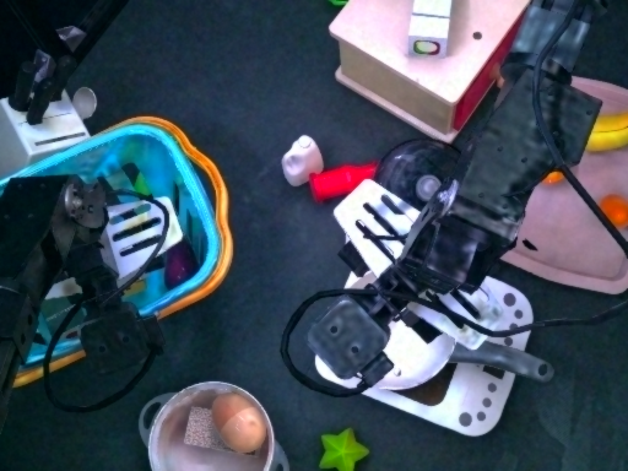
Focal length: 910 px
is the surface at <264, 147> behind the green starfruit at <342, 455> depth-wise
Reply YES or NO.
YES
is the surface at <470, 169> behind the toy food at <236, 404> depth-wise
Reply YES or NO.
NO
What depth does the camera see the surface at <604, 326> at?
90 cm
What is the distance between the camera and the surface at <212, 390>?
87 cm
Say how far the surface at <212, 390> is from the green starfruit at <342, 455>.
14 cm
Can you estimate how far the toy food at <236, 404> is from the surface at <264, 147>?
29 cm
